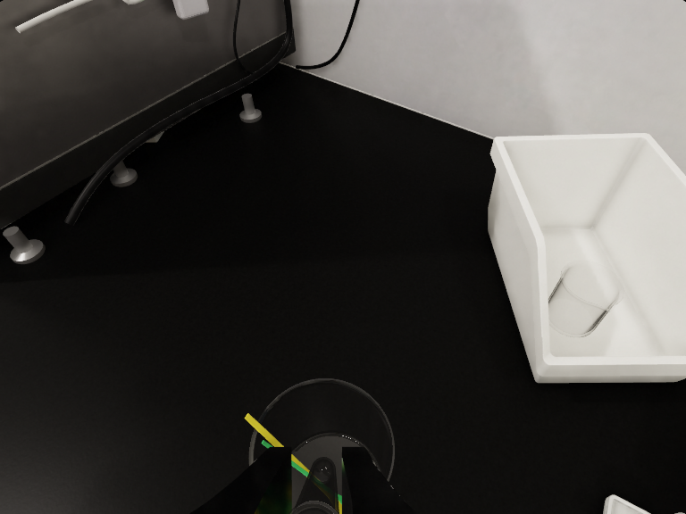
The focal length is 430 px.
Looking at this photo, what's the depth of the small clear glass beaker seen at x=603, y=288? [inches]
15.4 in or so.

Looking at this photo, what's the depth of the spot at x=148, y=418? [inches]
14.4 in or so.

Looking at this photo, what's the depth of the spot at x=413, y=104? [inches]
27.1 in or so.

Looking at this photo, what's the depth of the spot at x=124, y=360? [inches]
15.9 in or so.

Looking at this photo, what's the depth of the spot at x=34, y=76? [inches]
17.6 in or so.

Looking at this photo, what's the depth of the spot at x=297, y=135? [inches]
25.8 in or so.

